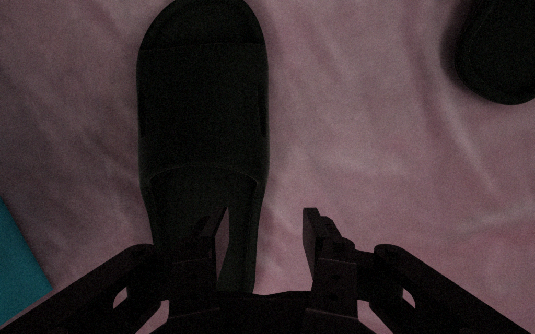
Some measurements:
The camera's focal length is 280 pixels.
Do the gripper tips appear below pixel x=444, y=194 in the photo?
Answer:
yes
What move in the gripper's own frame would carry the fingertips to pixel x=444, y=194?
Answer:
16.5 cm to the right; 1.9 cm down; 10.9 cm forward
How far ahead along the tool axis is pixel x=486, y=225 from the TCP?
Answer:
~10.7 cm
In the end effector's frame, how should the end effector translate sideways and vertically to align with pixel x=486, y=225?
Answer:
20.7 cm to the right; 4.8 cm down
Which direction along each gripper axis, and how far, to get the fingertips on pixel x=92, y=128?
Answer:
15.6 cm to the left; 4.2 cm up; 11.4 cm forward
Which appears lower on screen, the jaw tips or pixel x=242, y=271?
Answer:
pixel x=242, y=271
